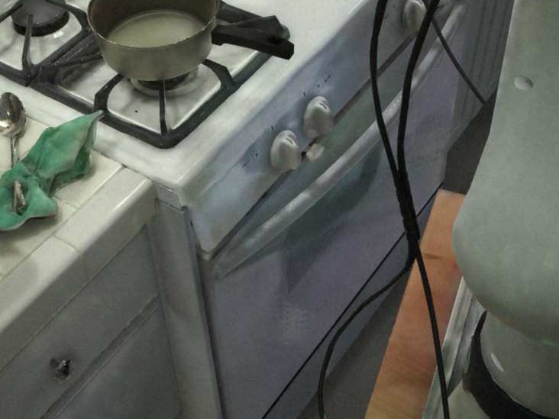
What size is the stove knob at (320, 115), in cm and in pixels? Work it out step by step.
Real size ≈ 3.8 cm
Edges: (303, 120), (332, 112)
Size in the image = √((332 − 303)² + (120 − 112)²) = 30 px
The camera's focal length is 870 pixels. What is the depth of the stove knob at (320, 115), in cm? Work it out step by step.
Distance from the camera = focal length × real size ÷ size in the image = 870 × 3.8 ÷ 30 = 110.2 cm
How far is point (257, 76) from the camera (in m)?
1.09
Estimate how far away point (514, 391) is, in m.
0.59
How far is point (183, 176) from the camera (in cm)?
97.2
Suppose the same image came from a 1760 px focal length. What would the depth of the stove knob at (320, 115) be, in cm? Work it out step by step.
Distance from the camera = focal length × real size ÷ size in the image = 1760 × 3.8 ÷ 30 = 222.9 cm
